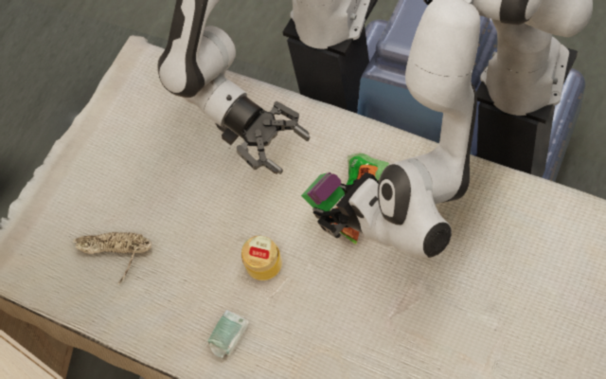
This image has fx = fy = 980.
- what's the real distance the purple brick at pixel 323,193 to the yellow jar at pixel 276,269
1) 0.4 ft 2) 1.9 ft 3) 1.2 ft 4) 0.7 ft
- 4)
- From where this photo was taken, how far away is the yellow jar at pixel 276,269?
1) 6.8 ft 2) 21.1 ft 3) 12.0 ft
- 1)
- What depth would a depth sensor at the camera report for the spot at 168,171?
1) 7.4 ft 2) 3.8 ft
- 1)
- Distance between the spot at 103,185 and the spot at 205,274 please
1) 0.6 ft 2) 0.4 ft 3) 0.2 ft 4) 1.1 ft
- 4)
